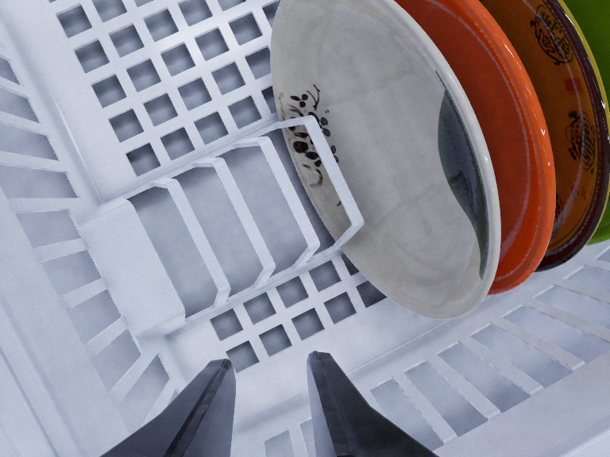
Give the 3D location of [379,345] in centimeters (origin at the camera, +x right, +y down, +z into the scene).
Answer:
(4.2, 6.6, 32.3)

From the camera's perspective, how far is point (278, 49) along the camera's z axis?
27.1 cm

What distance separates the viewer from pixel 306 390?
1.050 feet

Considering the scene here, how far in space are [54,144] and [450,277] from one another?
20.0 cm

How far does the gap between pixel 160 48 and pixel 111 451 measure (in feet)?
0.854

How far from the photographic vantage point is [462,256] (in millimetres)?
234

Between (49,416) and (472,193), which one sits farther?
(472,193)

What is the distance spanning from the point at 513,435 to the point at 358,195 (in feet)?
0.443

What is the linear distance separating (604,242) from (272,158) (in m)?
0.191

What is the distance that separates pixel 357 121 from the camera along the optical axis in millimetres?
265

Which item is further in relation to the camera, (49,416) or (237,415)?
(237,415)

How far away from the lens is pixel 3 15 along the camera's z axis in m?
0.298

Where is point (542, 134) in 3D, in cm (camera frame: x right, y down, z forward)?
(7.4, -2.9, 17.9)

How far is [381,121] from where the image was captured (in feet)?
0.810

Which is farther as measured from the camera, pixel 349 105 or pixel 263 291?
pixel 263 291

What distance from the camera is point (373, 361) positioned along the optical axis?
0.323 m

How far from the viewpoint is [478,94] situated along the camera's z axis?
0.719 feet
